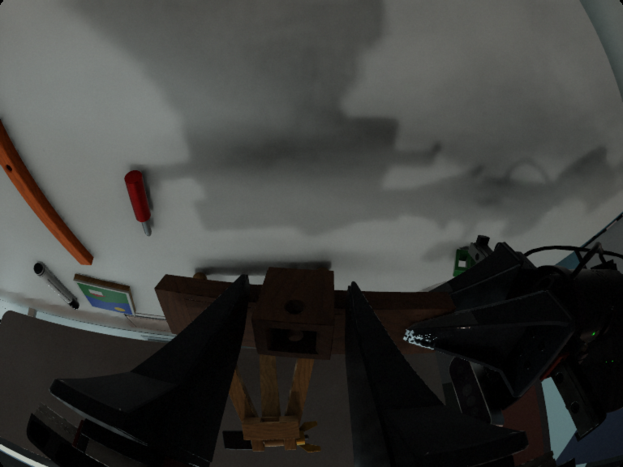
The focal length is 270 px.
Depth estimate for the orange wooden bar at x=76, y=249, please. Roughly is fine.
About 18 centimeters
Which has the lower depth value, the black rectangular block at x=235, y=438 or the marker at x=62, y=294?
The black rectangular block
Please tell me the depth of the canvas at x=105, y=296 as seen from the camera. Roughly is fine.
About 28 centimeters
How far does the camera sit from the spot at pixel x=382, y=55? Roughly is fine.
About 10 centimeters
How far from the camera would you say the spot at pixel x=450, y=106 is? Roughly is fine.
About 13 centimeters
What's the z-distance of the spot at pixel x=310, y=36 from the camera? Roughly is fine.
About 9 centimeters
Which of these is closer to the viewer: the spot at pixel x=422, y=176 or the spot at pixel x=88, y=151?
The spot at pixel x=88, y=151
So how far away from us is the spot at pixel x=541, y=173 in this picture? Roughly is fine.
About 18 centimeters
